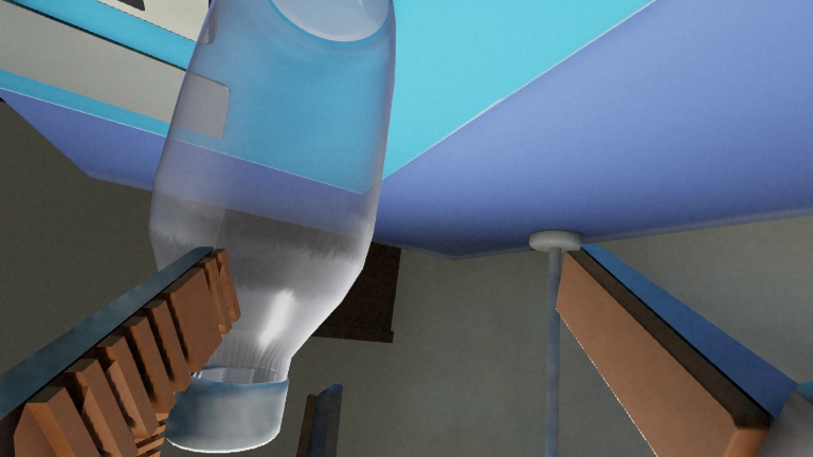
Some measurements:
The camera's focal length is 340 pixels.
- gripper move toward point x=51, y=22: left by 17.5 centimeters, up by 6.9 centimeters and forward by 13.3 centimeters
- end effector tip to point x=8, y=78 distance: 33.1 centimeters
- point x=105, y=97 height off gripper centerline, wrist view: up by 3.3 centimeters
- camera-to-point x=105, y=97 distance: 22.3 centimeters
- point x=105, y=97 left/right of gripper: left
